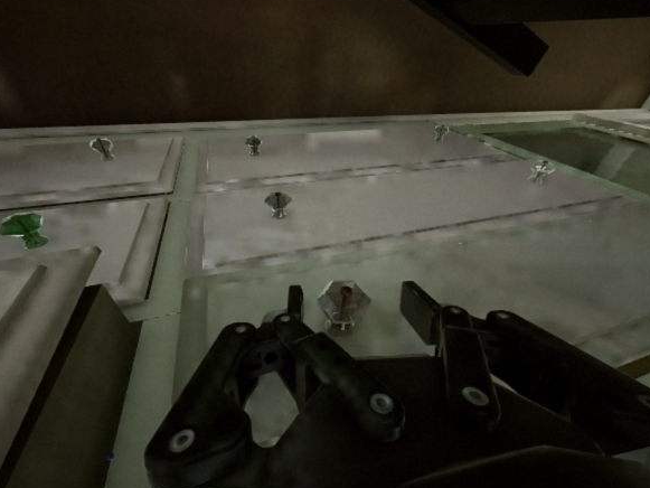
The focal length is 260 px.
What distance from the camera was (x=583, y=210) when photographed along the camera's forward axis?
1.273 ft

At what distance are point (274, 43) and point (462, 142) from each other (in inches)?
19.77

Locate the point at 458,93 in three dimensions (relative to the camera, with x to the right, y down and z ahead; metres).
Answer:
(0.418, -0.473, 0.862)

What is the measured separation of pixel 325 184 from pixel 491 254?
243mm

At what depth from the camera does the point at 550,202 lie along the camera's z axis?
397mm

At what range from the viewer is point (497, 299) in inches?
8.26

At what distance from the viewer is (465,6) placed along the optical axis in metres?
0.502

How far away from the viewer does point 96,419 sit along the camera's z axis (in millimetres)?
145

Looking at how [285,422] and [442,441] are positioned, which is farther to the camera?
[285,422]

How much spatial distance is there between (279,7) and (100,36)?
374 millimetres

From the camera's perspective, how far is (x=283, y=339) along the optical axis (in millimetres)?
103

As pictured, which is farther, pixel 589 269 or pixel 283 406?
pixel 589 269

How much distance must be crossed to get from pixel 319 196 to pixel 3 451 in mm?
338

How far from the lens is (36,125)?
56.4 cm

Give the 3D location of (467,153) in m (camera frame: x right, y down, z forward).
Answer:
(0.300, -0.190, 0.577)

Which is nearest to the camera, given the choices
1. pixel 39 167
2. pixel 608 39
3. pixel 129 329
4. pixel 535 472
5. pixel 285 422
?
pixel 535 472

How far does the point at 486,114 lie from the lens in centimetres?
92.4
